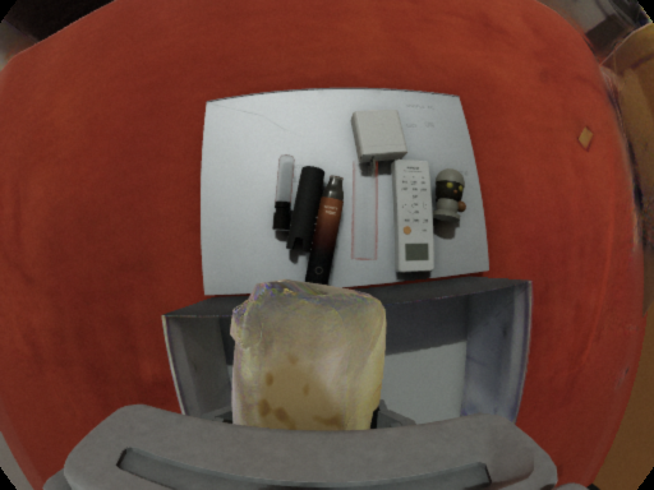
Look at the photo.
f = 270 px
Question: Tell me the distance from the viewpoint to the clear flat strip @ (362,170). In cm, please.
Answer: 28.0 centimetres

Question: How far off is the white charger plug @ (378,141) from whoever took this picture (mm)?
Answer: 281 millimetres

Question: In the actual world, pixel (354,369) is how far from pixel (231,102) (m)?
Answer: 0.329 metres

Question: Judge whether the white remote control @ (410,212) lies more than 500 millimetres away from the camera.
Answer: No

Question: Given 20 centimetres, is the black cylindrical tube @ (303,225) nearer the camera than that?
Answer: No

